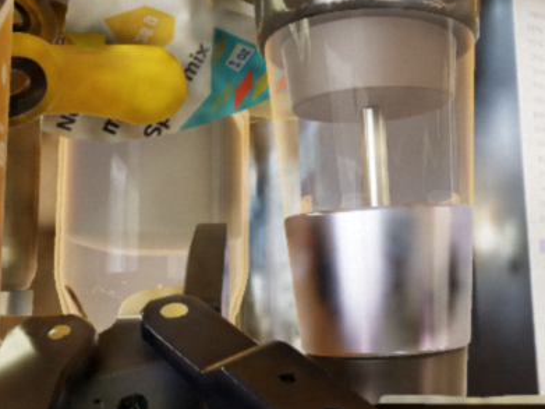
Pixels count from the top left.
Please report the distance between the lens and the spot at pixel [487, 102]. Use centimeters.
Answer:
21.1 centimeters
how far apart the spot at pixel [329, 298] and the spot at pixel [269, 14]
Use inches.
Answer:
2.8 inches
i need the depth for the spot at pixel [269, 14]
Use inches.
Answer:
6.5 inches
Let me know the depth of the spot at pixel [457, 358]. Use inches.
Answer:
6.1 inches
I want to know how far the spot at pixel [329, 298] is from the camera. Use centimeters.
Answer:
15.4 centimeters
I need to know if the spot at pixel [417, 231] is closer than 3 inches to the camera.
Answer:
nope
